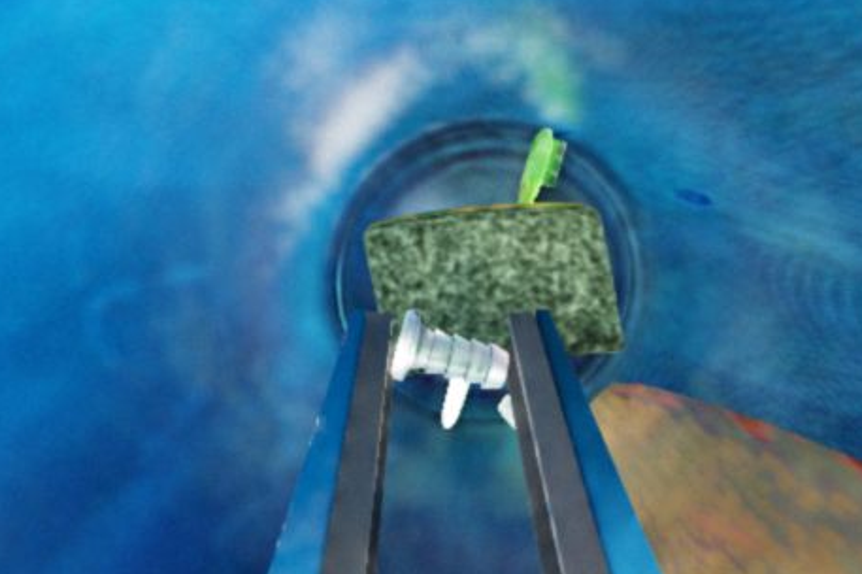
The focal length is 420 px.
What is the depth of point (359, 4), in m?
0.096
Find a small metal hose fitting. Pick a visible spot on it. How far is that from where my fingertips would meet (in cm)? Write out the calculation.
Where the fingertips would meet: at (451, 341), depth ~ 13.2 cm
Small metal hose fitting: at (421, 348), depth ~ 12.7 cm
Forward = object depth - fingertip depth = 12.7 - 13.2 = -0.5 cm
Right of the fingertips ~ -0.9 cm
Down from the fingertips ~ 0.3 cm
Distance = sqrt(forward**2 + right**2 + down**2) = sqrt((-0.5)**2 + (-0.9)**2 + 0.3**2) = 1.1 cm
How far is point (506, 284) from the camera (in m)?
0.193
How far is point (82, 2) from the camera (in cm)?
5.8
